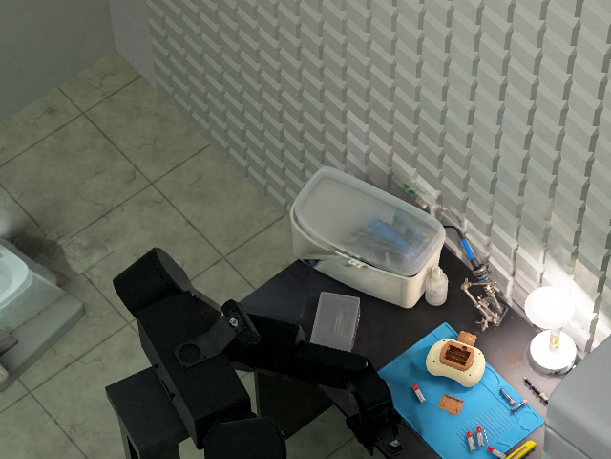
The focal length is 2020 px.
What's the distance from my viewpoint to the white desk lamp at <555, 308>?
4.22 m
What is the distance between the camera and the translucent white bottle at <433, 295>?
4.44 m
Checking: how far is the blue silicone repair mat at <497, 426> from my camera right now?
4.31 m
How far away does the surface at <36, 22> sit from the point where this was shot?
5.50 m
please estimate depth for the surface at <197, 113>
5.51 m
